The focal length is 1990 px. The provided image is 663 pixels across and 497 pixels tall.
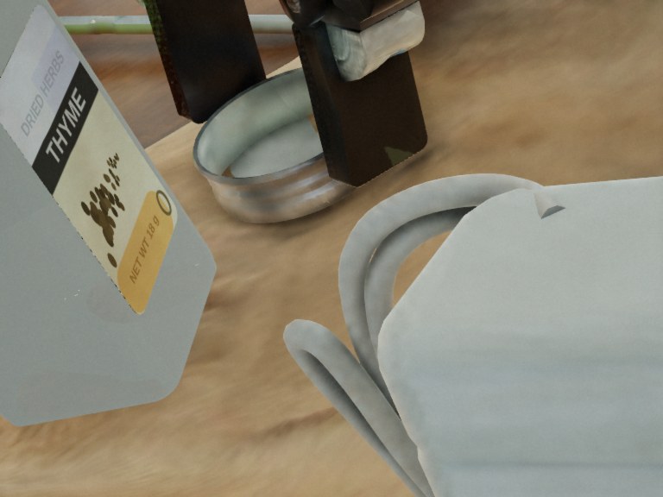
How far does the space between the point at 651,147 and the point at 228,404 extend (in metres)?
0.10

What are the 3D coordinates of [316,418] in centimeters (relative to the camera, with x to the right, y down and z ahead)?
(-0.3, 3.0, 34.8)

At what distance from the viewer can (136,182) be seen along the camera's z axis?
0.40 metres

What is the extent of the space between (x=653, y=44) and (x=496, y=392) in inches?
10.57

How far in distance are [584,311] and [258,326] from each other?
0.26m

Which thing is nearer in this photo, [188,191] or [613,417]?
[613,417]

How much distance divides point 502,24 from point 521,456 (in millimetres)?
297

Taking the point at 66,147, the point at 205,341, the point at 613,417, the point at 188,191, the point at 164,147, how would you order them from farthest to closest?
the point at 164,147
the point at 188,191
the point at 205,341
the point at 66,147
the point at 613,417

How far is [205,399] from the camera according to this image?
1.280 feet

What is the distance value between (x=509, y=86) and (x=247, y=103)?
6.5 centimetres

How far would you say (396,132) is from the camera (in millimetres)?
408

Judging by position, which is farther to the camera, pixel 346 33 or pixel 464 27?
pixel 464 27

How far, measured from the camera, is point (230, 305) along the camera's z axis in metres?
0.41

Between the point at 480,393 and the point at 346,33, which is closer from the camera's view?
the point at 480,393

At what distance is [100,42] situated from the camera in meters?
0.56

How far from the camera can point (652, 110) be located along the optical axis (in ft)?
1.29

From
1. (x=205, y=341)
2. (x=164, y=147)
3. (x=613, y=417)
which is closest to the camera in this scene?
(x=613, y=417)

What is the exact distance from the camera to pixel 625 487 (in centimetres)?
15.3

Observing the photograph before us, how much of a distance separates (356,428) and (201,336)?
203 millimetres

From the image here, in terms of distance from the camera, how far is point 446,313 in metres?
0.16

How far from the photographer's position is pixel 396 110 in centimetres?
40.7

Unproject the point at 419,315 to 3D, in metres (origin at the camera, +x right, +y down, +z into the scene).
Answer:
(0.007, 0.005, 0.160)

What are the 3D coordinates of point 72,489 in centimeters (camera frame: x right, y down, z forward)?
(-4.8, 4.5, 36.8)
